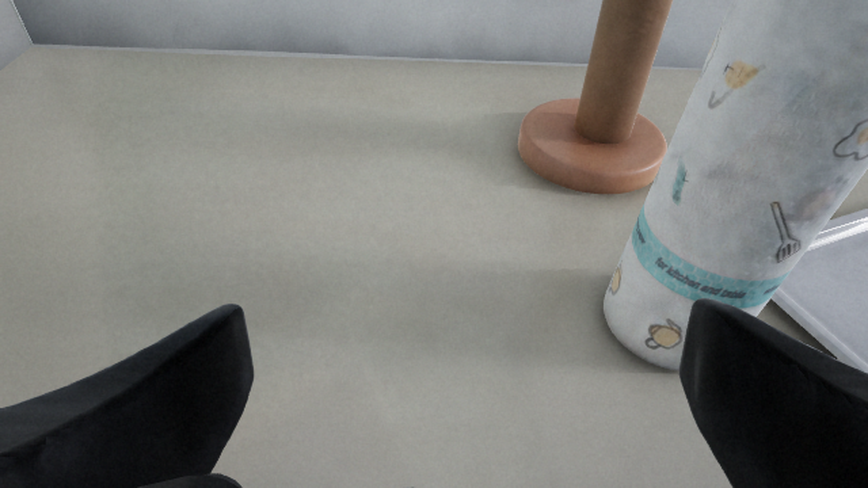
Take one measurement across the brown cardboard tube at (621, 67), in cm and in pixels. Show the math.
Physical size ≈ 4.8 cm
Edge pixels: (590, 58), (649, 76)
Size in the image = √((649 − 590)² + (76 − 58)²) = 62 px
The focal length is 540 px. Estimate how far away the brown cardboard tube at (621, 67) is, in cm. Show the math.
Distance = focal length × physical size / size in the image = 540 × 4.8 / 62 = 41.8 cm
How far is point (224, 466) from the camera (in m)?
0.27
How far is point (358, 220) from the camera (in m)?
0.41
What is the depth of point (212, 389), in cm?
10.8
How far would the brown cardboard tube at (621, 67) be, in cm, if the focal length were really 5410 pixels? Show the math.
Distance = focal length × physical size / size in the image = 5410 × 4.8 / 62 = 418.8 cm
